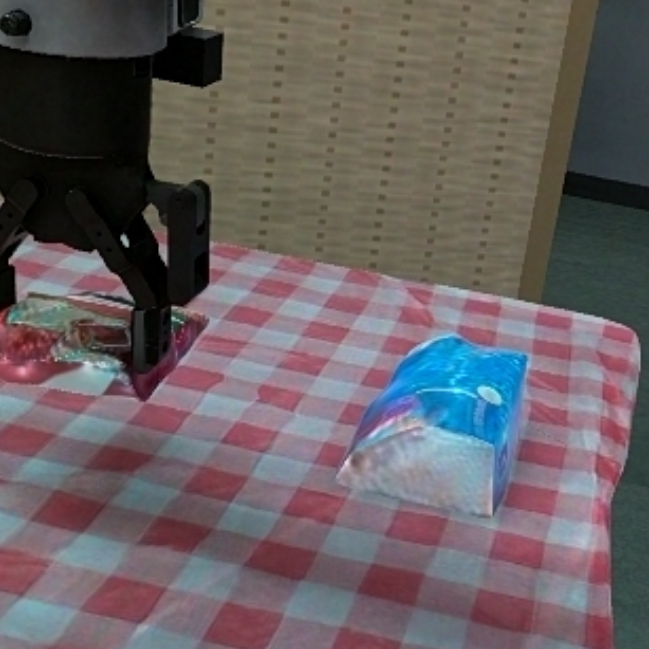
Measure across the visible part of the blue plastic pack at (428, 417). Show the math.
Real size: about 9.8 cm
Endpoints: (370, 404), (517, 439)
Size in pixels = sqrt((517 - 370)^2 + (439 - 404)^2) = 151 px
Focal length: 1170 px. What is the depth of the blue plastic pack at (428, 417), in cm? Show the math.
Depth = focal length * real size / size in pixels = 1170 * 9.8 / 151 = 75.9 cm
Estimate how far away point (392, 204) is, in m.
1.37
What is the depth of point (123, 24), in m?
0.53
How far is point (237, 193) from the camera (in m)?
1.31
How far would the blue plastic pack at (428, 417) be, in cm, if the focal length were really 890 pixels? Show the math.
Depth = focal length * real size / size in pixels = 890 * 9.8 / 151 = 57.8 cm
